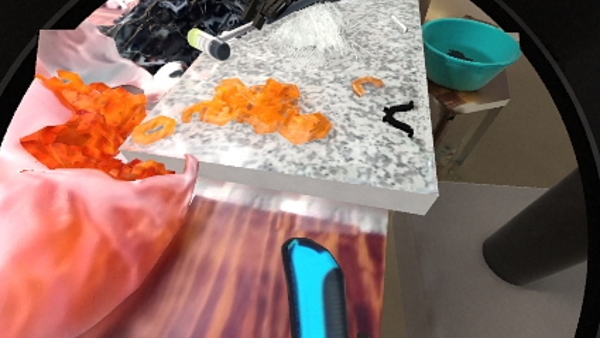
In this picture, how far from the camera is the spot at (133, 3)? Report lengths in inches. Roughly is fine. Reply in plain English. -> The spot at (133, 3) is at a depth of 18 inches.
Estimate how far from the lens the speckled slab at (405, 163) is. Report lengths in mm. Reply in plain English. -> The range from the camera to the speckled slab at (405, 163) is 237 millimeters.
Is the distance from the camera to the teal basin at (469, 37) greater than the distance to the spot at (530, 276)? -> yes
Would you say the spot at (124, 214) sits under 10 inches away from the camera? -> yes
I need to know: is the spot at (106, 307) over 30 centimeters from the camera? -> no
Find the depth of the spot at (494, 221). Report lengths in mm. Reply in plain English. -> In camera coordinates, the spot at (494, 221) has a depth of 700 millimeters.
